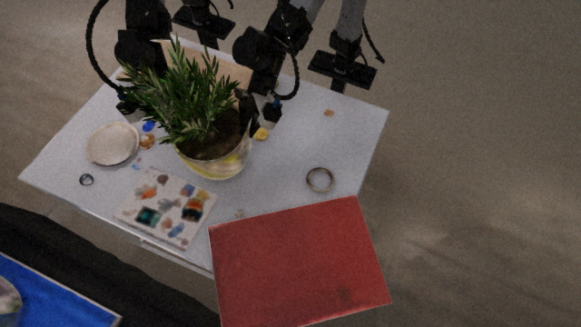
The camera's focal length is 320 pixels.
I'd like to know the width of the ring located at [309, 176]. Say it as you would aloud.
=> Seven centimetres
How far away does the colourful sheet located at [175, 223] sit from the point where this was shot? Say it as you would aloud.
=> Seventy-eight centimetres
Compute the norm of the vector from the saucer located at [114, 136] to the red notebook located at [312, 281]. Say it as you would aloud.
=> Sixty-six centimetres
